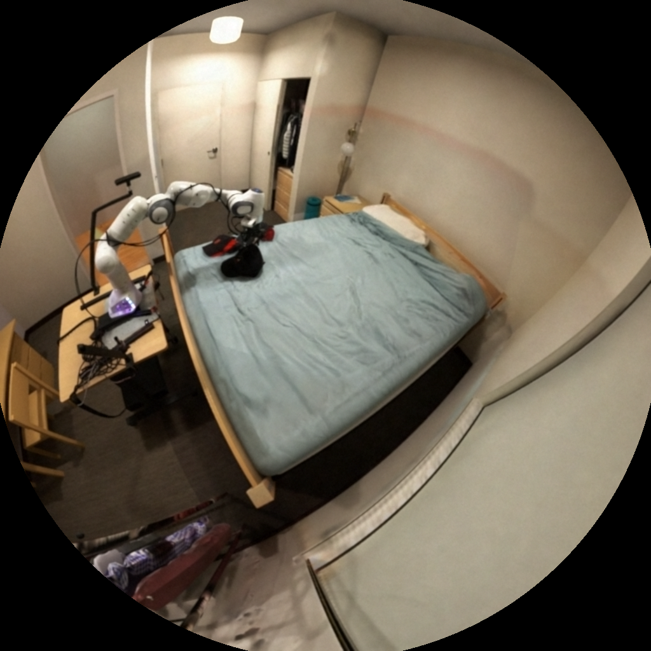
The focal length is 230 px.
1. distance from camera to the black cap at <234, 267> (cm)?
124.5 centimeters from the camera.
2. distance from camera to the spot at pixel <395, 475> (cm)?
102.0 centimeters from the camera.
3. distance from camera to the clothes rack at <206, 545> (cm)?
45.6 centimeters from the camera.
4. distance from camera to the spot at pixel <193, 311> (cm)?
104.2 centimeters from the camera.
